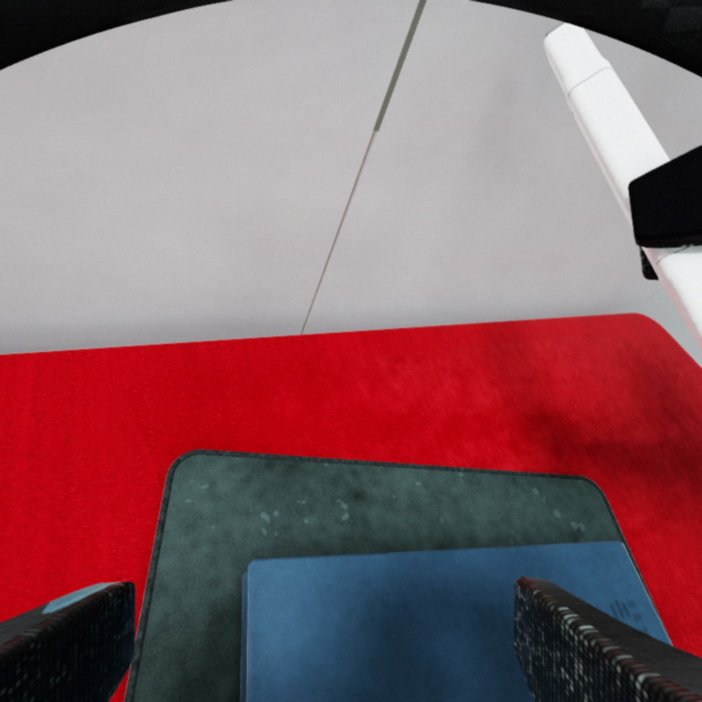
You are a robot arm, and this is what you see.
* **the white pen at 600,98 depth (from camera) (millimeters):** 154
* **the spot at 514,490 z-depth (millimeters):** 279
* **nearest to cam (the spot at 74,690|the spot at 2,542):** spot at 74,690
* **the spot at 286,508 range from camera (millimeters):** 226
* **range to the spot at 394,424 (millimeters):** 284
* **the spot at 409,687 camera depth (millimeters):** 177
